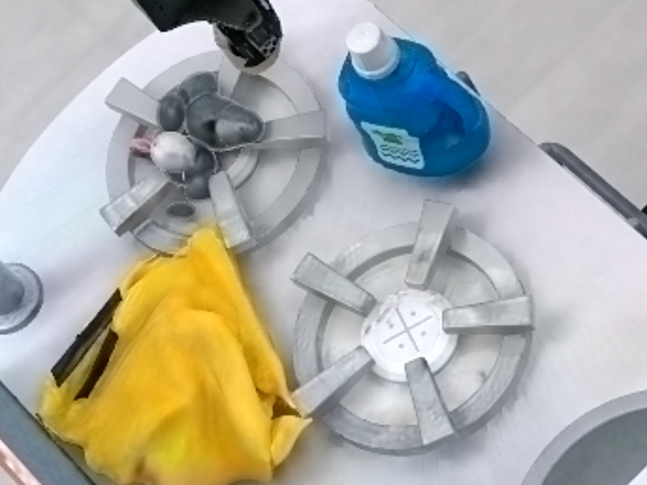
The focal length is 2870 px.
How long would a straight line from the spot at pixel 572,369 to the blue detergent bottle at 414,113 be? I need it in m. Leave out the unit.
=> 0.15
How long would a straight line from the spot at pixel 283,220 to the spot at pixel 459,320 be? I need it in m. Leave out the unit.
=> 0.13
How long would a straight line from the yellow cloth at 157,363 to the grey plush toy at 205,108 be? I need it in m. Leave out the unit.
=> 0.15
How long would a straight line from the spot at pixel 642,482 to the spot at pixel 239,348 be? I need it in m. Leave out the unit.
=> 0.49
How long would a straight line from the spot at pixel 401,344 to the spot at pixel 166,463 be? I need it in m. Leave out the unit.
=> 0.14
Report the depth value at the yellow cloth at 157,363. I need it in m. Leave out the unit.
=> 1.50
